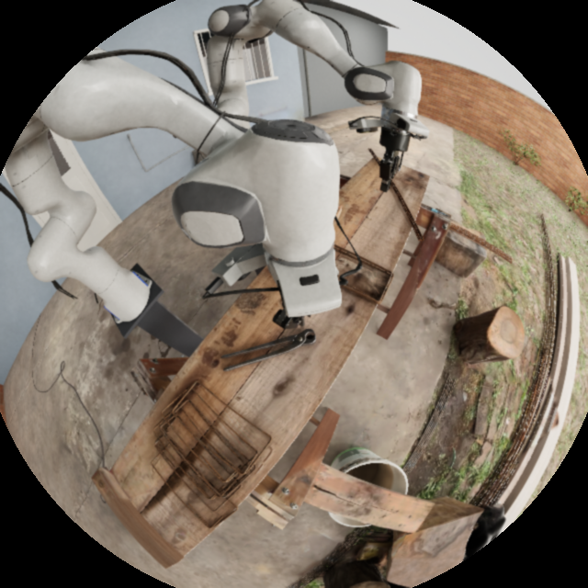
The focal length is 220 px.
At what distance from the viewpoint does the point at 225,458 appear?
0.334 meters

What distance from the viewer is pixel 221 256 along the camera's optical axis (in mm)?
1628

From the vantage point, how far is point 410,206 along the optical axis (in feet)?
2.256

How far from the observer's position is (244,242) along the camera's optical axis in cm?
20.1

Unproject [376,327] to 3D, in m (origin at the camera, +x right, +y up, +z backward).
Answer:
(0.487, -0.199, -1.221)

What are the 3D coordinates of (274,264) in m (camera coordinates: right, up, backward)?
(-0.022, 0.033, -0.242)

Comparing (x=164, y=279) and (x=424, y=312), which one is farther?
(x=164, y=279)

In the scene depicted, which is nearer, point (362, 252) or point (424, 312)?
point (362, 252)

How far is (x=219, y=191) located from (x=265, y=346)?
36.0 centimetres

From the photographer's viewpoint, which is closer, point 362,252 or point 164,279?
point 362,252

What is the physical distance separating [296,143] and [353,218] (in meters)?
0.587

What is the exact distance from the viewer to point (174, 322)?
76.1 centimetres

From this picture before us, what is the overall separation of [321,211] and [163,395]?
1.743 feet

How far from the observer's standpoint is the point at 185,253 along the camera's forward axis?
5.603ft

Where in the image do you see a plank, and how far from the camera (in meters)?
(339, 490), 0.521 meters

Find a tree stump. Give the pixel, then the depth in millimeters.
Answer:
(497,344), 763 millimeters

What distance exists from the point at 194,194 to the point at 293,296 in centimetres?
14.2

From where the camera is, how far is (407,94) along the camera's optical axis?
11.06 inches

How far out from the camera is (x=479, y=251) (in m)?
1.077
